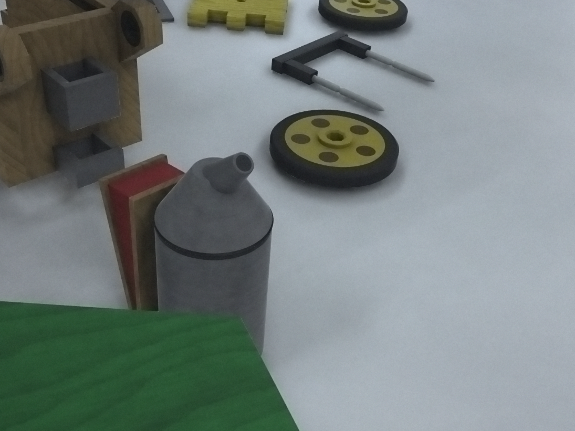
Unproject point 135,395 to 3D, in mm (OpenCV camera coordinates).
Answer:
(-22, 26, 106)

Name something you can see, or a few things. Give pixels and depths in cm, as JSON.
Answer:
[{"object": "bee smoker", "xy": [217, 210], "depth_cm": 25.0}, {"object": "board", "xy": [250, 13], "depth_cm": 59.9}, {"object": "wheel", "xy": [316, 140], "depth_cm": 43.7}, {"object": "black bracket", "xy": [295, 66], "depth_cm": 52.8}]

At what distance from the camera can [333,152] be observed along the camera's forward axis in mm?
427

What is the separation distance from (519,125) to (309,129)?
0.160 m

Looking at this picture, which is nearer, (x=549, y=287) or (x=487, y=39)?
(x=549, y=287)

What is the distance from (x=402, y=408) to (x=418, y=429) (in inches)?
0.45

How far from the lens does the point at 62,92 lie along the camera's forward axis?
0.341 m

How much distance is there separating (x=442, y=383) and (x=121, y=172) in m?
0.162

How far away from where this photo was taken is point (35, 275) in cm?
34.4

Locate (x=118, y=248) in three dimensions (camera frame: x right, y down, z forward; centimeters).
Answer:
(-7.1, 1.4, 30.3)

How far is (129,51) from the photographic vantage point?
36.7 cm

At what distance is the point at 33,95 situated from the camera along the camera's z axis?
1.167 ft

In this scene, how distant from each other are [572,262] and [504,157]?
0.105 m

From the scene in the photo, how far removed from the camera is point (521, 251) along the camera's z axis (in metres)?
0.385

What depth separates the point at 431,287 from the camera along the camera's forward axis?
35.6cm

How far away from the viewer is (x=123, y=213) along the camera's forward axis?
29.1 centimetres

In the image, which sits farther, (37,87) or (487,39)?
(487,39)

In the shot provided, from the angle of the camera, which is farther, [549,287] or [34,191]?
[34,191]
